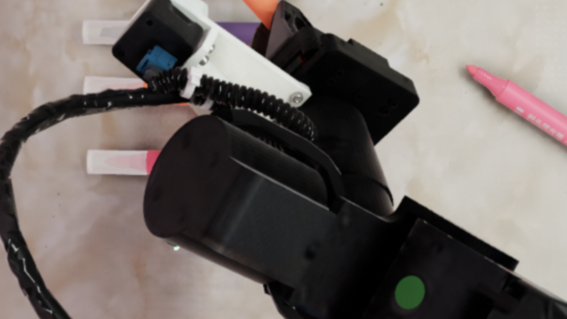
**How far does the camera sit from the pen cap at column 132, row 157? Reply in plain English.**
Somewhere near 820mm.

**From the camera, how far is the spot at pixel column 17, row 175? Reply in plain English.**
That's 834mm.

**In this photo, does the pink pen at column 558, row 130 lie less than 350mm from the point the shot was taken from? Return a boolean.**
False

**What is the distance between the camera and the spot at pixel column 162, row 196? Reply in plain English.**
The camera is 577mm from the spot at pixel column 162, row 196.

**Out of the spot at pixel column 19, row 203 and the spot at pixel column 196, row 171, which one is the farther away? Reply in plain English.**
The spot at pixel column 19, row 203 is more distant.

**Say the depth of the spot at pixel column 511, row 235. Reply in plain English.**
Approximately 837mm.

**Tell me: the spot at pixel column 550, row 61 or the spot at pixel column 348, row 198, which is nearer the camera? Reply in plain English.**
Closer: the spot at pixel column 348, row 198

